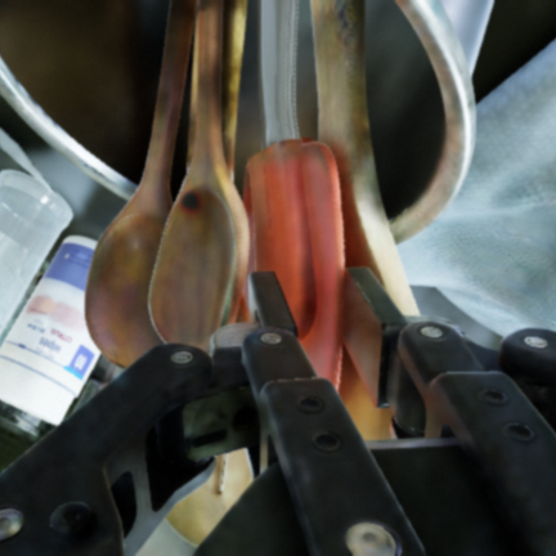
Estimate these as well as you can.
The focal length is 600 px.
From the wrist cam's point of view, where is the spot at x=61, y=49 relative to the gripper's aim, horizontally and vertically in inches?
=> left: 3 inches / up: 3 inches
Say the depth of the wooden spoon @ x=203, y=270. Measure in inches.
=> about 8 inches
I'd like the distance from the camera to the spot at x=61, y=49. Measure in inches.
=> about 8 inches
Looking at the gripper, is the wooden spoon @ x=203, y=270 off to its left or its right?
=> left
